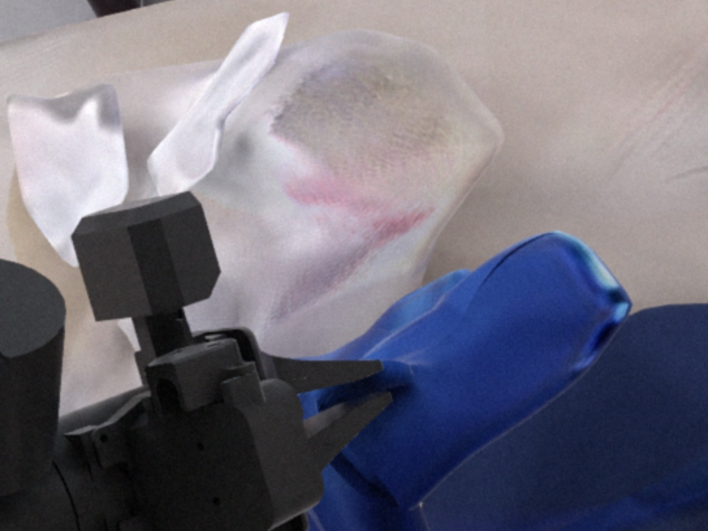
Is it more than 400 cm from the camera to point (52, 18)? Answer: no
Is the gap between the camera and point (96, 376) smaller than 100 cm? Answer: no
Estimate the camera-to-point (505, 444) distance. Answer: around 135 cm
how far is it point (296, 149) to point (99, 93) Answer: around 10 cm
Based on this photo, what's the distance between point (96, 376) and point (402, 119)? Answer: around 19 cm
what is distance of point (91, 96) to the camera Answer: around 138 cm
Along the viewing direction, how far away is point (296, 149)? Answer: around 135 cm
